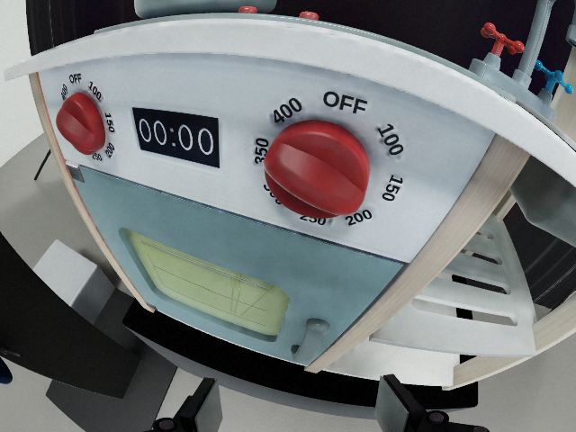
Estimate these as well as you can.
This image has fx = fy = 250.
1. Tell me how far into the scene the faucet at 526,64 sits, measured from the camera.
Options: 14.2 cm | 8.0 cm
14.2 cm
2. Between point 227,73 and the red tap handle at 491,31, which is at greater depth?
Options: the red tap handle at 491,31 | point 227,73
the red tap handle at 491,31
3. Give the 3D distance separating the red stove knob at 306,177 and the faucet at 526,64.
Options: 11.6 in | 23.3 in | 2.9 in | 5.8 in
11.6 in
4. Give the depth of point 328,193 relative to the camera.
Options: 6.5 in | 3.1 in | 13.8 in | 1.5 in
3.1 in
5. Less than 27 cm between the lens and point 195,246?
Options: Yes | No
Yes
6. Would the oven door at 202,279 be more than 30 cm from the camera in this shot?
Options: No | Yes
No
